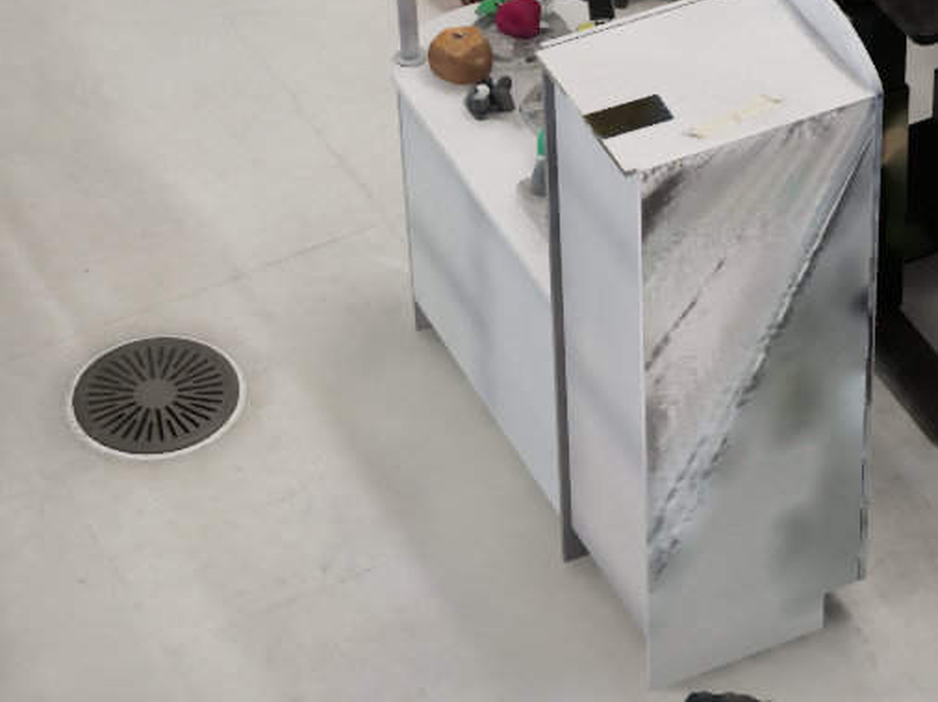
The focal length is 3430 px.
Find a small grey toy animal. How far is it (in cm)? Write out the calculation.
Pixel: (501, 99)
Edge pixels: (463, 102), (511, 95)
Size in the image = √((511 − 463)² + (102 − 95)²) = 49 px
Physical size ≈ 6.1 cm
Distance from the camera = focal length × physical size ÷ size in the image = 3430 × 6.1 ÷ 49 = 427.0 cm
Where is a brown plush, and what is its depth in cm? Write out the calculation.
Pixel: (447, 50)
Edge pixels: (428, 55), (492, 55)
Size in the image = 492 − 428 = 64 px
Physical size ≈ 8.2 cm
Distance from the camera = focal length × physical size ÷ size in the image = 3430 × 8.2 ÷ 64 = 439.5 cm
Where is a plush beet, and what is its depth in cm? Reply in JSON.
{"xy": [510, 12], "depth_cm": 445.2}
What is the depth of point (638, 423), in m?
3.99
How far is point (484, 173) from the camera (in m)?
4.29
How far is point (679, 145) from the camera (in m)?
3.72
